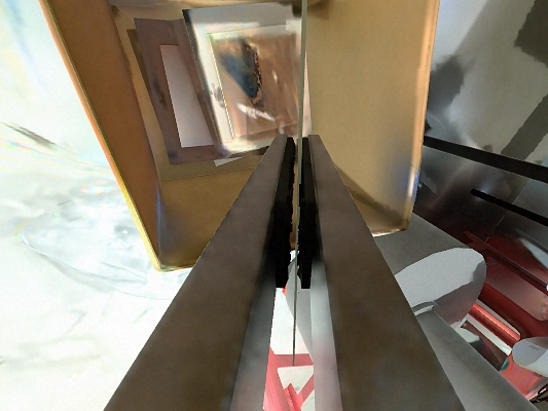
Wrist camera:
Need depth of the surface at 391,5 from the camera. 24.2 centimeters
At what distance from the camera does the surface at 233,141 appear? 40.4 centimeters
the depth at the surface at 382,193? 32.5 centimeters
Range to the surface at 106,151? 17.6 centimeters
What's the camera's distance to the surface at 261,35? 34.3 centimeters
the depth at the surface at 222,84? 35.7 centimeters
